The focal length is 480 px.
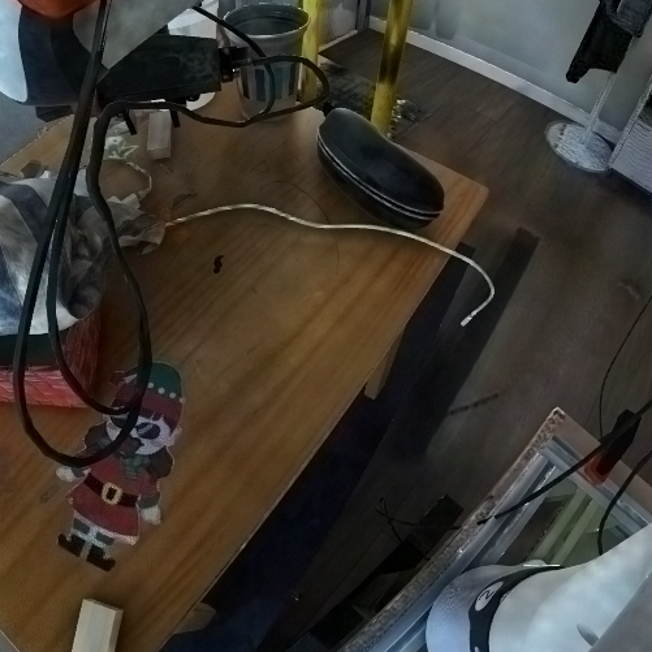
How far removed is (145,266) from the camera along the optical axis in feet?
1.36

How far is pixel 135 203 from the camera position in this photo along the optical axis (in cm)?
43.6

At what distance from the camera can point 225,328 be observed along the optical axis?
0.39 m

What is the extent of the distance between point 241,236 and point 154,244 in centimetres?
8.3

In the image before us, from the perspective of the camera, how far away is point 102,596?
27.2 centimetres

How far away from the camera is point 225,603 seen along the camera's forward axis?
0.73m

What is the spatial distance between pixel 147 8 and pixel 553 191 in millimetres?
2060

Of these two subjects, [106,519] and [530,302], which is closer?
[106,519]

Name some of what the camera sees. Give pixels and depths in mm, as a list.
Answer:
- wooden block [155,133]: 491 mm
- black glasses case [396,188]: 405 mm

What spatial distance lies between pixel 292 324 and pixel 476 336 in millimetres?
1207

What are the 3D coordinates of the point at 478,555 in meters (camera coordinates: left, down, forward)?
(-0.168, 0.261, 0.485)

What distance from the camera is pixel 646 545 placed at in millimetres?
214

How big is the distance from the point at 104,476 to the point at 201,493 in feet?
0.24

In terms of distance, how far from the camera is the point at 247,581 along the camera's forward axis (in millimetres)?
750

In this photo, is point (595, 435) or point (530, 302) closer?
point (595, 435)

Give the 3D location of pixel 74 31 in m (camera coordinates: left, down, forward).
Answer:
(0.103, -0.116, 0.150)

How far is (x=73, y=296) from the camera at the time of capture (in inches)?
11.28

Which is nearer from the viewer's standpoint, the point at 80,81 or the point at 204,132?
the point at 80,81
